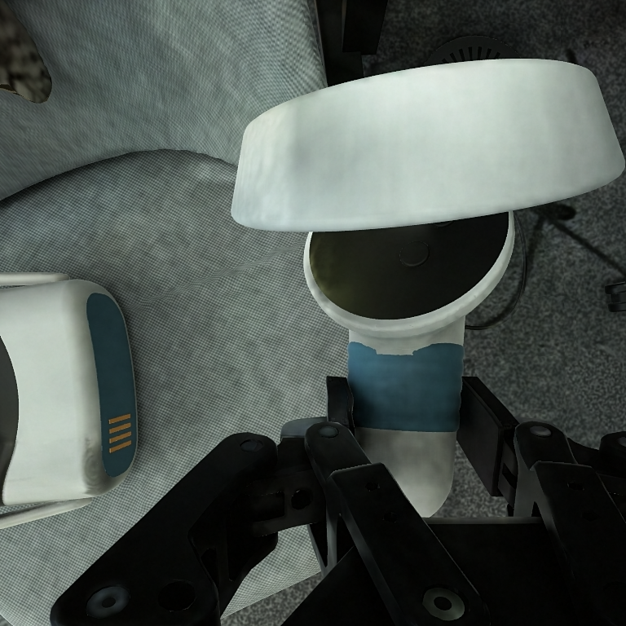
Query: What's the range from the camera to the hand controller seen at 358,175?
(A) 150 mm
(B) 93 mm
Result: (B) 93 mm
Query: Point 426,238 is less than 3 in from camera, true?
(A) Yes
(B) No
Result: (B) No
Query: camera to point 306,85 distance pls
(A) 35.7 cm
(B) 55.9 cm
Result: (A) 35.7 cm
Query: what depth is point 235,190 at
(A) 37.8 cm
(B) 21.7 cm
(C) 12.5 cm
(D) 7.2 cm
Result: (C) 12.5 cm
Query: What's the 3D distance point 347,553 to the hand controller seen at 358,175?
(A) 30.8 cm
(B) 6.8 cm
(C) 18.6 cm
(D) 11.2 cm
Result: (B) 6.8 cm
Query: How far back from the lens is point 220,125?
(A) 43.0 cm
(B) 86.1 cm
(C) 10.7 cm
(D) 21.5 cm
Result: (A) 43.0 cm
